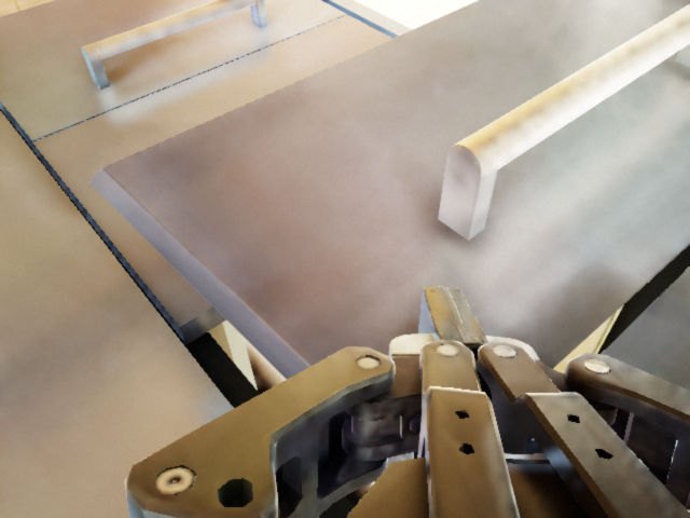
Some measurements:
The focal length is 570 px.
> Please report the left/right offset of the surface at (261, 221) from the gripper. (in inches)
It's 2.3in to the left.
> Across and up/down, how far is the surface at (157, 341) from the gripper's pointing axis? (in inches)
It's 4.9in to the left and 2.7in down.
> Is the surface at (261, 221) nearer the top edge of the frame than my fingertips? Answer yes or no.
Yes.
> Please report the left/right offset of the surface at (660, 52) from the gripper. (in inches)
It's 3.6in to the right.
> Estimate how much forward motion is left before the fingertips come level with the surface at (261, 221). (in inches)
Looks like 1.8in.
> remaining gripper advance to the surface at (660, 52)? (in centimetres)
7.0cm ahead.
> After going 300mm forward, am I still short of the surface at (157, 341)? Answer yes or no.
No.
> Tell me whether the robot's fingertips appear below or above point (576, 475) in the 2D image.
In the 2D image, the robot's fingertips are above point (576, 475).
